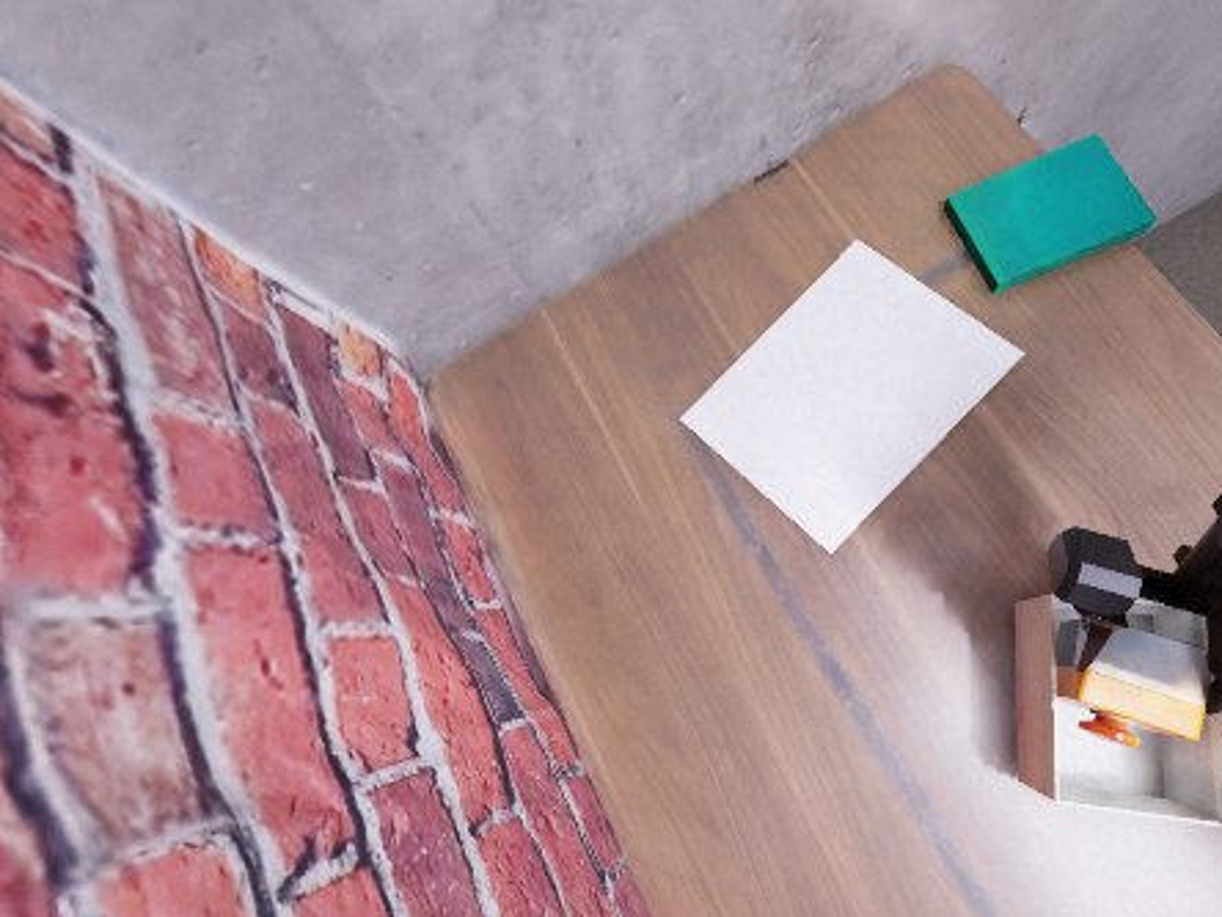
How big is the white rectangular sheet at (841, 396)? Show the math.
True span ≈ 28.1 cm
Edges: (755, 487), (940, 295)
Apparent span = √((940 − 755)² + (487 − 295)²) = 267 px
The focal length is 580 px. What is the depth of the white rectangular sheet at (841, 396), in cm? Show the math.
Distance = focal length × true span / apparent span = 580 × 28.1 / 267 = 61.0 cm
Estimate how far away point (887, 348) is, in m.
0.605
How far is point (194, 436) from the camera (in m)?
0.343
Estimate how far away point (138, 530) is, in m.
0.286
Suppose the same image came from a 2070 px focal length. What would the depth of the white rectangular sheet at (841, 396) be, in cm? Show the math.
Distance = focal length × true span / apparent span = 2070 × 28.1 / 267 = 217.9 cm
